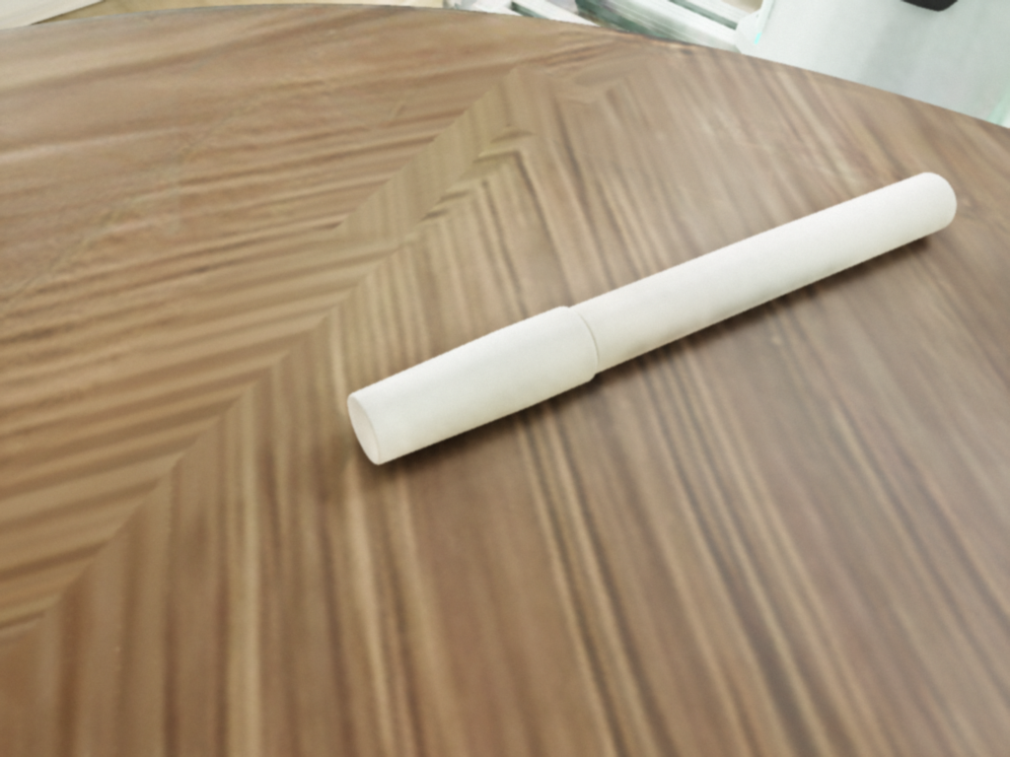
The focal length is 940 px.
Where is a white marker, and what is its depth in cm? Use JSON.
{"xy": [632, 314], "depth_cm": 18.1}
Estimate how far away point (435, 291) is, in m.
0.199
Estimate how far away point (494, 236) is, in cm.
21.2
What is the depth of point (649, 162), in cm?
23.4
